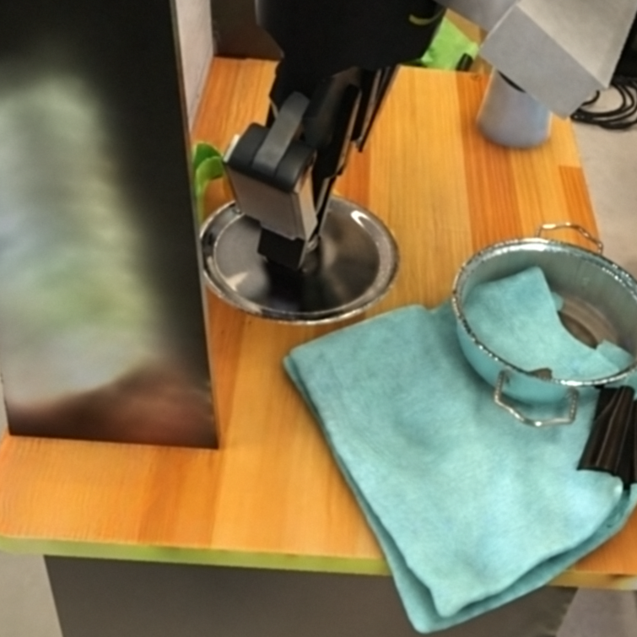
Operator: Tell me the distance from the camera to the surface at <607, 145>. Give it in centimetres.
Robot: Around 164 cm.
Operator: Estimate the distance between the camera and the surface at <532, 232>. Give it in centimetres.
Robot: Its depth is about 56 cm.
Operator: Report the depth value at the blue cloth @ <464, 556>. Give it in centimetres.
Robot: 40 cm, roughly.
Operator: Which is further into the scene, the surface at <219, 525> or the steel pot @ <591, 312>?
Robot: It's the steel pot @ <591, 312>.
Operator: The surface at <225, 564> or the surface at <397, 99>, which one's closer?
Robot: The surface at <225, 564>, it seems.
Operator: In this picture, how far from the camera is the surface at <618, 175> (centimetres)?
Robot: The surface at <618, 175> sits about 158 cm away.
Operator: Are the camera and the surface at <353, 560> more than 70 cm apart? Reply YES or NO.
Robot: NO
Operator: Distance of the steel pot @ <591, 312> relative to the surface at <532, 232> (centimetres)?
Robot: About 8 cm, straight-line.
